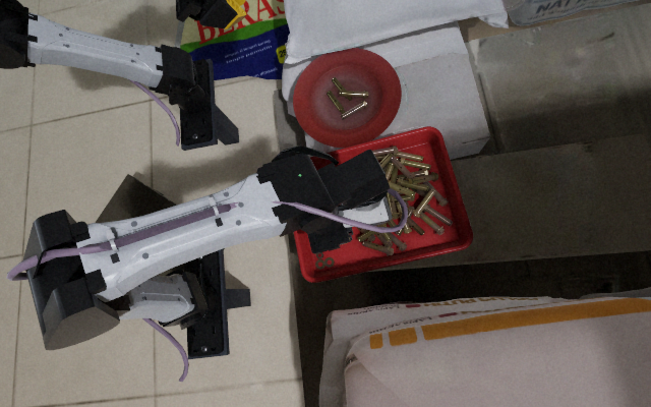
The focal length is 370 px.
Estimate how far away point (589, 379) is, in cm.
35.9
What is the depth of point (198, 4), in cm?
52.6
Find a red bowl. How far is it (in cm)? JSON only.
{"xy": [372, 75], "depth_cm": 76.4}
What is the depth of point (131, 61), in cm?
65.3
